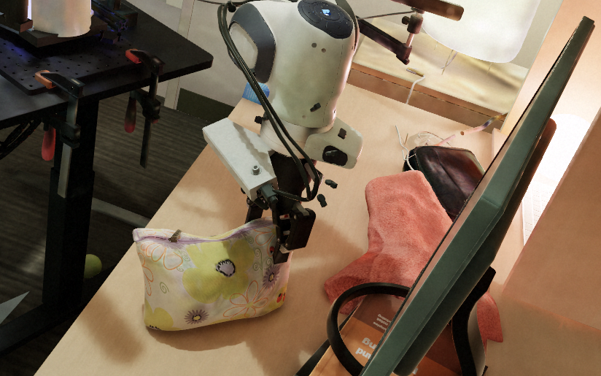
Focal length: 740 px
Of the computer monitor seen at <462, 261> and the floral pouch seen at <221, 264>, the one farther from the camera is the floral pouch.
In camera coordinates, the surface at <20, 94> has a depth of one hundred thirty-three centimetres.
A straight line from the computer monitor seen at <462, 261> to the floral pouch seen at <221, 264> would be forty-six centimetres long.
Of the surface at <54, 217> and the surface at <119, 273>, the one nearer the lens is the surface at <119, 273>.
